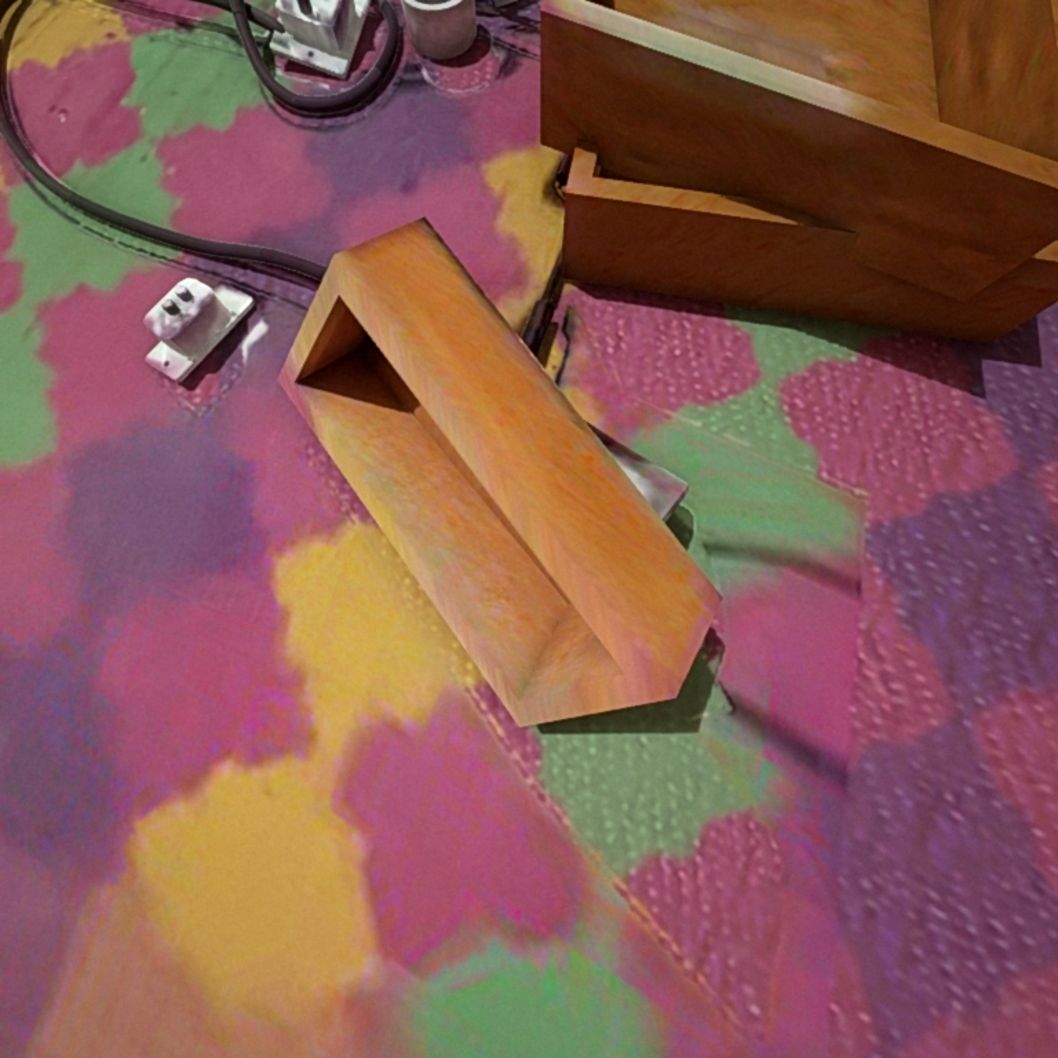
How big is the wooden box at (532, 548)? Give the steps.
True size ≈ 17.3 cm
Edge pixels: (322, 279), (652, 702)
Size in pixels = √((652 - 322)² + (702 - 279)²) = 536 px
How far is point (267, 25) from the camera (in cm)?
24.8
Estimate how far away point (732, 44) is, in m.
0.190
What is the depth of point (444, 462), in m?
0.194
